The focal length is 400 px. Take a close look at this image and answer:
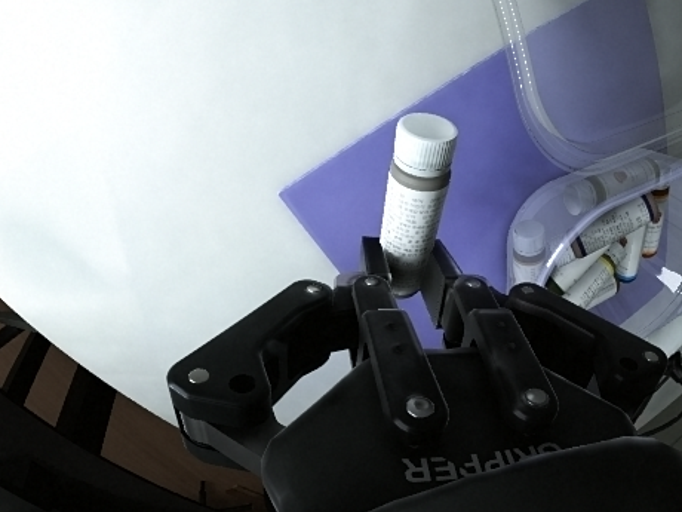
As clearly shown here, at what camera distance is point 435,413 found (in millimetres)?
71

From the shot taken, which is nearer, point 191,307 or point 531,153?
point 531,153

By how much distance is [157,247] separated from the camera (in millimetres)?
212

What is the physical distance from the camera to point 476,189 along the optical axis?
0.219 m

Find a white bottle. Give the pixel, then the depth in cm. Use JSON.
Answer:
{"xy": [405, 242], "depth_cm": 14.6}

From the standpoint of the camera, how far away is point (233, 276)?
231 mm

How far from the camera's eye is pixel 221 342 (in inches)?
3.66

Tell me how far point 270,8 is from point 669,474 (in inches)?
7.64

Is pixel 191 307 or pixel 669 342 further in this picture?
pixel 669 342

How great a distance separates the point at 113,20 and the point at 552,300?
0.212 metres

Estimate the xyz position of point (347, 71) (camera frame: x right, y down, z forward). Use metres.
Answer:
(0.004, -0.086, 0.173)

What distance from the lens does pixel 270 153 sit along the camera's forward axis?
19.1cm

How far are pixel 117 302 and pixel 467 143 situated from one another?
0.769 ft

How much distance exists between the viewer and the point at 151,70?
15.6cm

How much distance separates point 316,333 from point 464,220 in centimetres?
14.4

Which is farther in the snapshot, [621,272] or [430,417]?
[621,272]

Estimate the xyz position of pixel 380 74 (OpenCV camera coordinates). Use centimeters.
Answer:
(2.0, -8.6, 17.6)

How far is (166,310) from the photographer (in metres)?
0.240
